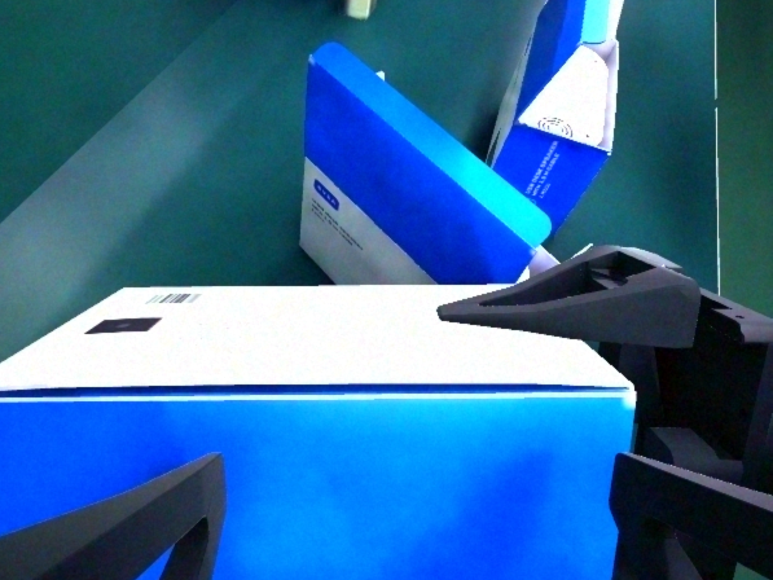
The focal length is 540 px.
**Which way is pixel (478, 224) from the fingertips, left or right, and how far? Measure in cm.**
right 5.0

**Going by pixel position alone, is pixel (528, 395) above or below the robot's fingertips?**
Above

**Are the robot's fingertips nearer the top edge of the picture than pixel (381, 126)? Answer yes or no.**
No

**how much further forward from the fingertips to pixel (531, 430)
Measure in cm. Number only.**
2.3

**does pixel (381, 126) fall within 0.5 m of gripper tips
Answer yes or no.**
Yes

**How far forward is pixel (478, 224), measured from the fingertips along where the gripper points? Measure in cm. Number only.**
17.7

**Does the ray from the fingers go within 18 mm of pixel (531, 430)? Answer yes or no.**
No

